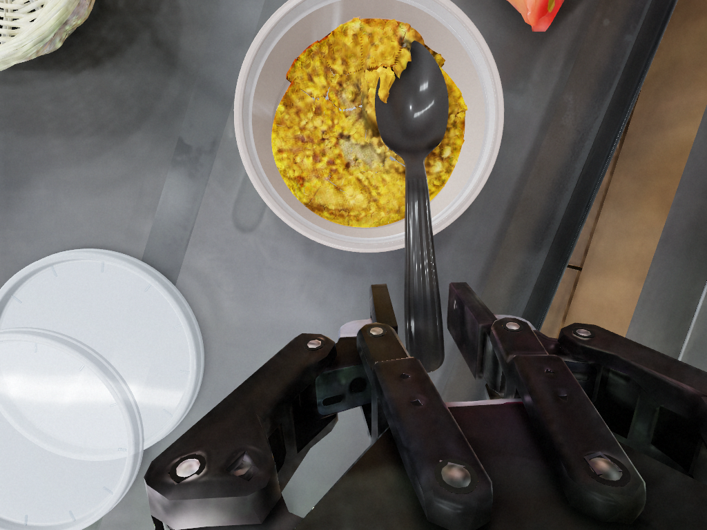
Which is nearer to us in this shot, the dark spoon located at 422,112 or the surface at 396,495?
The surface at 396,495
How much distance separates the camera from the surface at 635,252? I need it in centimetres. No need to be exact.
28 cm
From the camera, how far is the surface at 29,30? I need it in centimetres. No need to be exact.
15 cm
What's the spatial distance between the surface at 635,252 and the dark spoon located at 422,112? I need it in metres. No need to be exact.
0.19 m
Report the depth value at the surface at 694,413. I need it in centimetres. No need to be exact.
9 cm
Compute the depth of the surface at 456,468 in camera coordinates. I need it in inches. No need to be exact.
3 in
